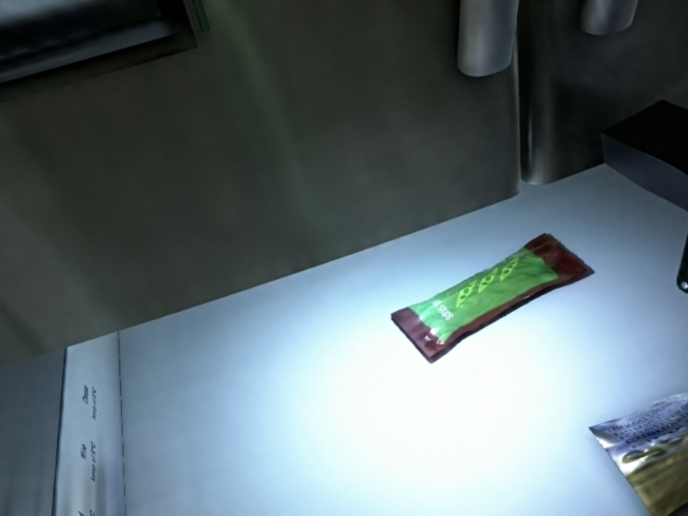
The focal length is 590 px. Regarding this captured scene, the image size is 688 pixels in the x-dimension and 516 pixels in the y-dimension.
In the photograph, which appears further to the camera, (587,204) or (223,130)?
(587,204)

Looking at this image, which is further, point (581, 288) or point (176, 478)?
point (581, 288)

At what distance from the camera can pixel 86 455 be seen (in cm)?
41.5

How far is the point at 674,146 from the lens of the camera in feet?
0.94

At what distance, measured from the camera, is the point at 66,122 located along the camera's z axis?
257 millimetres

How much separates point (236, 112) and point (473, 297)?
0.29m

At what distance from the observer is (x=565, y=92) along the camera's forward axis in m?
0.33

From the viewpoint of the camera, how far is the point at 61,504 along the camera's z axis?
355 mm

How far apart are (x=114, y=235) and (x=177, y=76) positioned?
8.6cm

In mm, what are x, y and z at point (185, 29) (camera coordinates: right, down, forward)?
(-68, -98, 253)

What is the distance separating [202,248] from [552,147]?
0.675 feet

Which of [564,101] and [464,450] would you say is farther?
[464,450]

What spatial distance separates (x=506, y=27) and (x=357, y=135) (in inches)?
3.32

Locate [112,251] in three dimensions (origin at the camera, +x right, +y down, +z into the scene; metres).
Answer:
(-0.117, -0.003, 0.295)

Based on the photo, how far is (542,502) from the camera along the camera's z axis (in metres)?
0.37

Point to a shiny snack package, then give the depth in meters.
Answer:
(682, 462), 0.351 meters

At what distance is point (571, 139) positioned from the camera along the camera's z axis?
346 millimetres

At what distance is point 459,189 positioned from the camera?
1.108 feet
